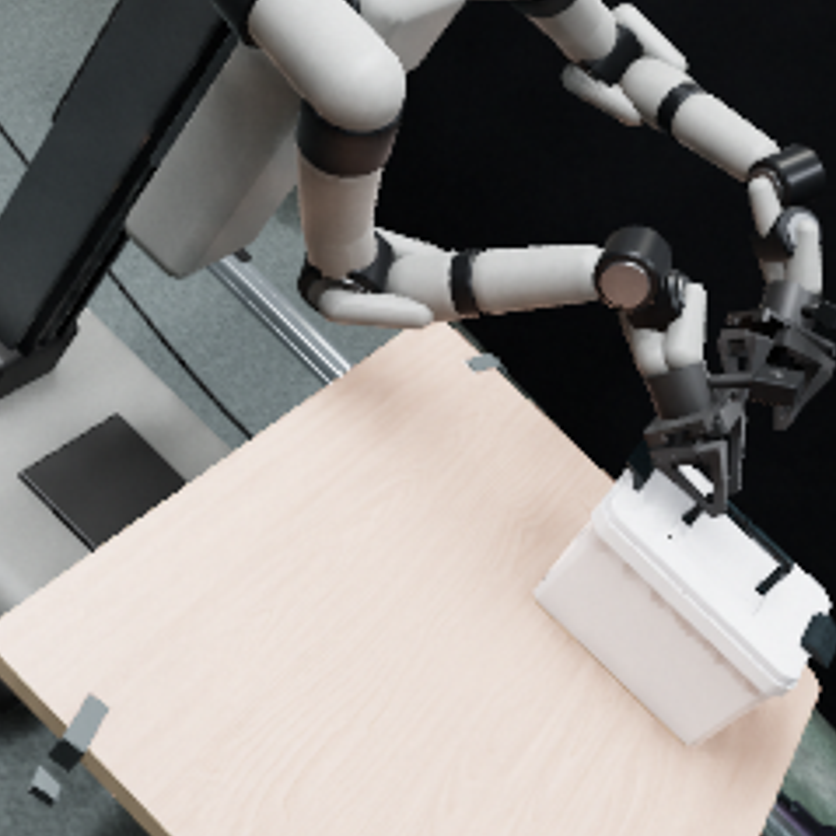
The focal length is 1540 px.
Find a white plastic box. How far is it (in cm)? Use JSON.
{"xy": [638, 641], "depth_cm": 147.2}
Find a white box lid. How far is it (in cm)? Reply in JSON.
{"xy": [753, 617], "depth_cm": 143.9}
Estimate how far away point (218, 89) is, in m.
1.511
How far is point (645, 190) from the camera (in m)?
2.412
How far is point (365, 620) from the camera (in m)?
1.366
